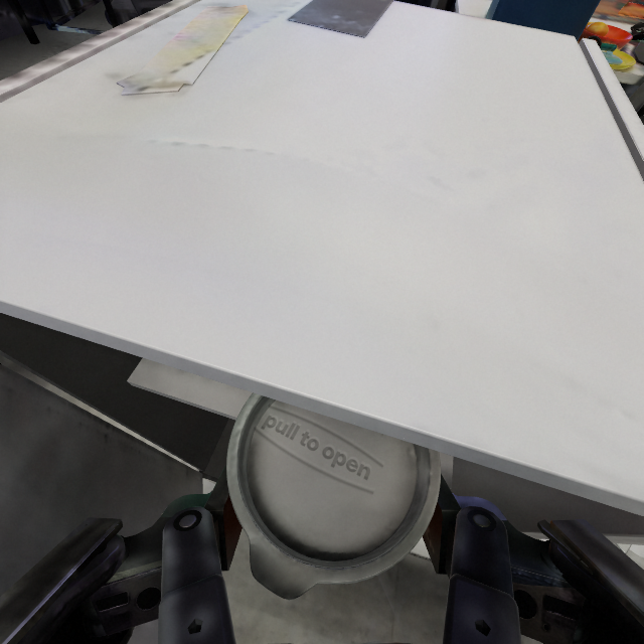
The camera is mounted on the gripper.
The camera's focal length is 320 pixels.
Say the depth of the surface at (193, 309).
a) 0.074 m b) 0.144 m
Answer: a
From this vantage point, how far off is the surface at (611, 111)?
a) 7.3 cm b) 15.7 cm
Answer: b
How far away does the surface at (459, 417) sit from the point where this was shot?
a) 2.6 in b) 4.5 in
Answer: a
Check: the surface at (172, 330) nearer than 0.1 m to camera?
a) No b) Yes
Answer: b
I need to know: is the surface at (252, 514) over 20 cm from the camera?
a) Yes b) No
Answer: b
